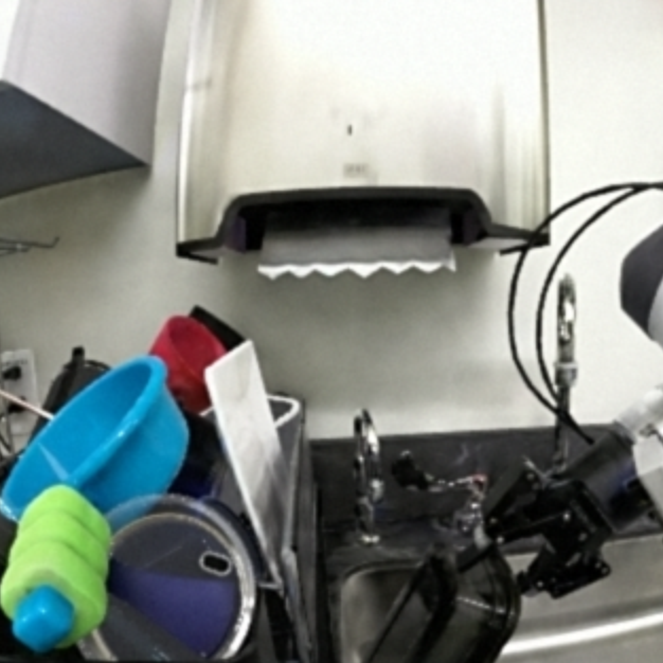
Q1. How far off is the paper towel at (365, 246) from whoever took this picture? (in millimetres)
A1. 480 mm

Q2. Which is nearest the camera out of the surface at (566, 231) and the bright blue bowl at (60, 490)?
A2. the bright blue bowl at (60, 490)

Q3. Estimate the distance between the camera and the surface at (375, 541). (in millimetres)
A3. 551 mm

